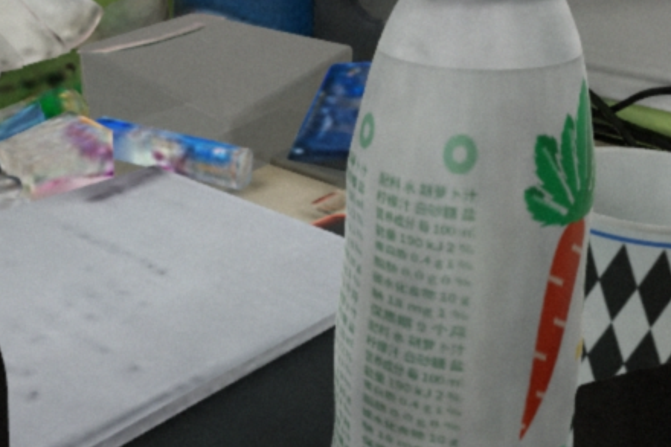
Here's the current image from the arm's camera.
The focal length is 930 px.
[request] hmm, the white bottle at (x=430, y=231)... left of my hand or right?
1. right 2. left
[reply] 1. right
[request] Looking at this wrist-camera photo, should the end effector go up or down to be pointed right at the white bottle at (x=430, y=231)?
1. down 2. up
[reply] 2. up
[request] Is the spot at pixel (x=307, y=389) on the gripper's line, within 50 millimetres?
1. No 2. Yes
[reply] 1. No
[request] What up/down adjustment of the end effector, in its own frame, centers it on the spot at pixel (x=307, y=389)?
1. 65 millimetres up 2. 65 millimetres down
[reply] 2. 65 millimetres down
